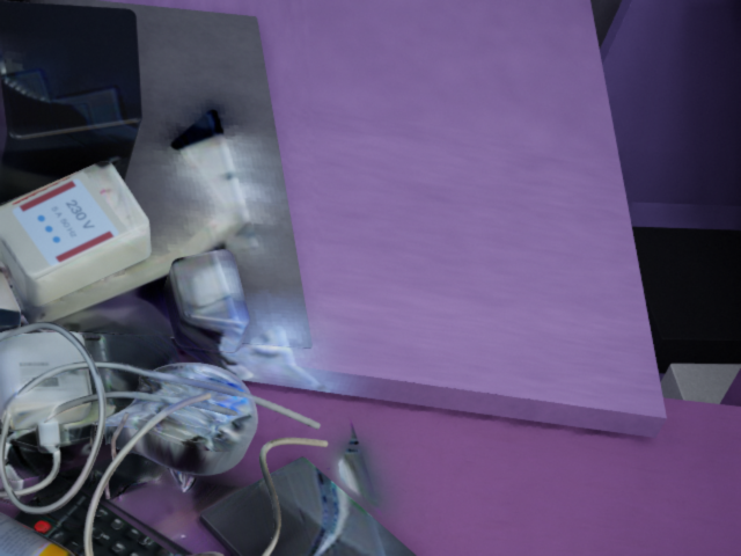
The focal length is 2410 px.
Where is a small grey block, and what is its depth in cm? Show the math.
Position in the image: (192, 313)
Opposite edges: (195, 255), (217, 350)
Size in the image = √((217 - 195)² + (350 - 255)²) = 98 px
Actual size ≈ 5.5 cm
Distance from the camera = focal length × actual size / size in the image = 2410 × 5.5 / 98 = 135.3 cm
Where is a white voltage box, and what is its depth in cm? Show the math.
Position in the image: (41, 254)
Opposite edges: (3, 262), (137, 203)
Size in the image = √((137 - 3)² + (262 - 203)²) = 146 px
Actual size ≈ 7.9 cm
Distance from the camera = focal length × actual size / size in the image = 2410 × 7.9 / 146 = 130.4 cm
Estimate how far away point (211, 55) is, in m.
1.485
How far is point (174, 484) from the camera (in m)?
1.287
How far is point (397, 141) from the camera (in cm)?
148.1
